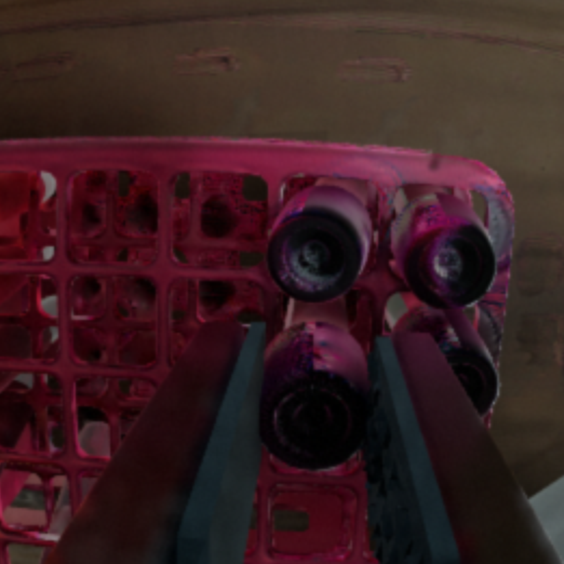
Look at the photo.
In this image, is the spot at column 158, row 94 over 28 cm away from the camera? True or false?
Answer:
false
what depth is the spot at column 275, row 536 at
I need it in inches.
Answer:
Roughly 6.8 in from the viewpoint.
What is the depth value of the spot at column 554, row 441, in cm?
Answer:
Maybe 19.7 cm.
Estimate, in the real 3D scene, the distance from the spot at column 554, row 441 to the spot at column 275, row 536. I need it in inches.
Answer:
It's about 3.7 in.
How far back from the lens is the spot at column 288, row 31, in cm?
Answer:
Around 18.2 cm.
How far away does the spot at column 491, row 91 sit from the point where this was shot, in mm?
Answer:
182 mm or so.
